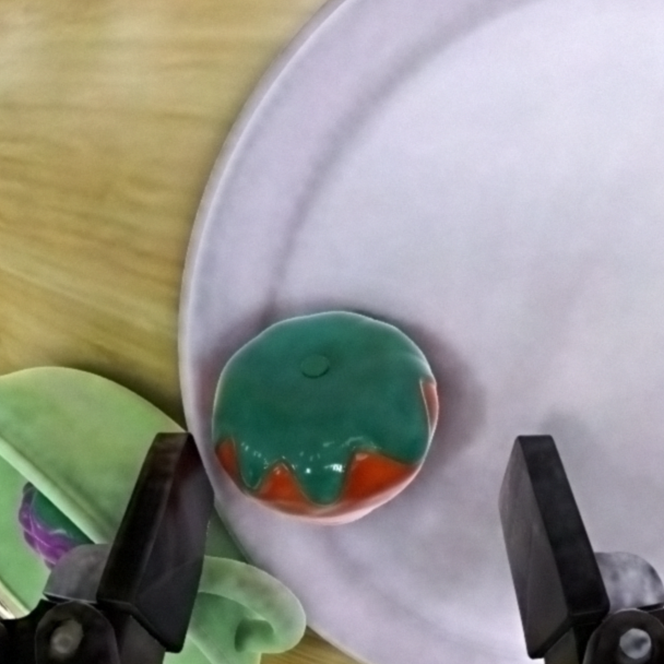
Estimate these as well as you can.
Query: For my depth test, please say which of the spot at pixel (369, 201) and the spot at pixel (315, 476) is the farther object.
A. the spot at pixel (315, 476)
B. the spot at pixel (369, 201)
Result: B.
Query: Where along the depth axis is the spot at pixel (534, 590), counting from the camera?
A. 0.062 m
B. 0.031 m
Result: A.
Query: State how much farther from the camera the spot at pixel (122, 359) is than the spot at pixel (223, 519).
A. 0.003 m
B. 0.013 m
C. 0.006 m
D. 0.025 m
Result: D.
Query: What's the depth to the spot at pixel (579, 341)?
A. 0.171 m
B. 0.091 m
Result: B.
